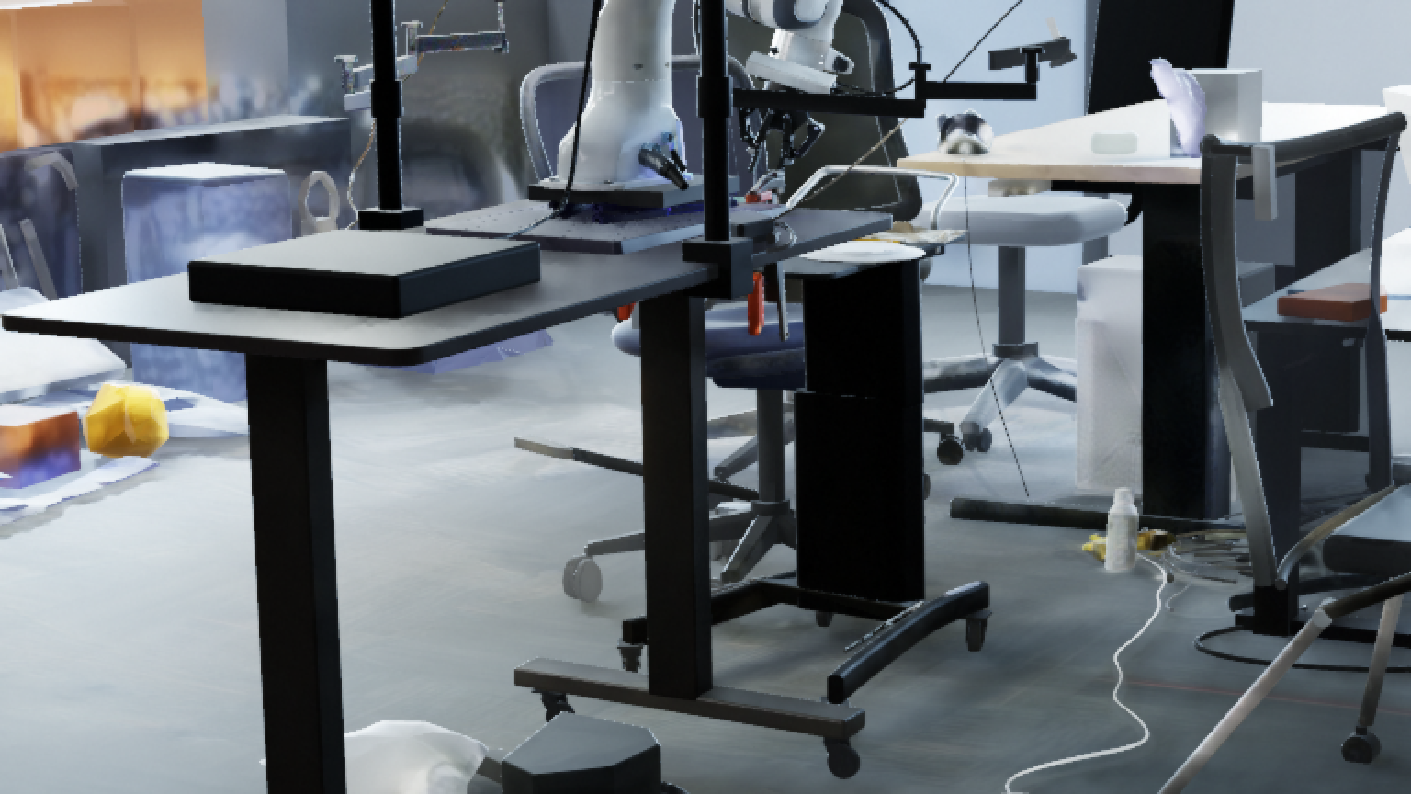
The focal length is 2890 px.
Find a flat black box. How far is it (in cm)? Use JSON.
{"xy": [324, 274], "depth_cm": 326.5}
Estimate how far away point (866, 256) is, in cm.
434.1
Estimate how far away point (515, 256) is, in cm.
342.2
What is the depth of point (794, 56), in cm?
441.3
